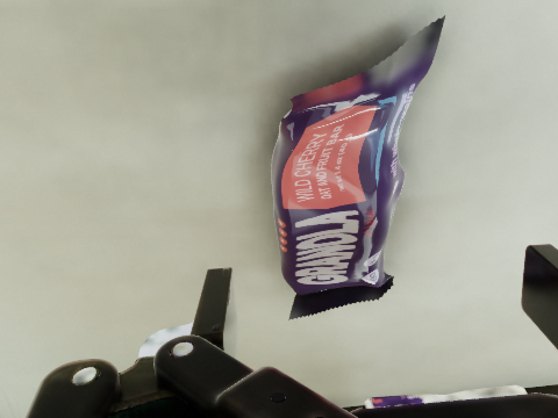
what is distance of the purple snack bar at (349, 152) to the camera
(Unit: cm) 15.3cm
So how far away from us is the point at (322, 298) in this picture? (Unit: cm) 23.7cm
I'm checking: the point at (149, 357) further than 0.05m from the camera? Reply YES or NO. YES
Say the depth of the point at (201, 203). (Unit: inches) 7.7in
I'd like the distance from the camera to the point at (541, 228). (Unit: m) 0.226m
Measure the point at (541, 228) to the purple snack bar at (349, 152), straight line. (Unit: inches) 4.7in
